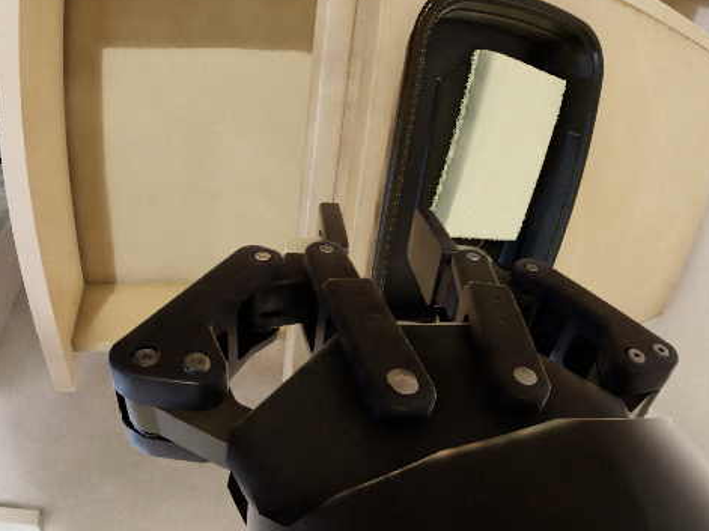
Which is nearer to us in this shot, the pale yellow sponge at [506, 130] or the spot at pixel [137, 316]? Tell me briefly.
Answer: The pale yellow sponge at [506, 130] is nearer.
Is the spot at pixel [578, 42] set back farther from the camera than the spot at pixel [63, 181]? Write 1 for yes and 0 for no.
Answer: 0
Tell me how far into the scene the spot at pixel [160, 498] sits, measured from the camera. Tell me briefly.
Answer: Approximately 34.7 centimeters.
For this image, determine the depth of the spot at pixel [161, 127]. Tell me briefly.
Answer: Around 36.4 centimeters.
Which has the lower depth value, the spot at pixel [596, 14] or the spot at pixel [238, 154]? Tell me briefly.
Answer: The spot at pixel [596, 14] is nearer the lens.
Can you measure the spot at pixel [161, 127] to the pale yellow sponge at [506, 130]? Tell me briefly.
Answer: roughly 29.5 centimeters
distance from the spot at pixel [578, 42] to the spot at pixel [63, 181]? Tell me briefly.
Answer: Estimated: 41.9 centimeters.
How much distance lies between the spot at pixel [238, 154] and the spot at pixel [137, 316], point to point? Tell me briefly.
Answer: About 18.5 centimeters apart.
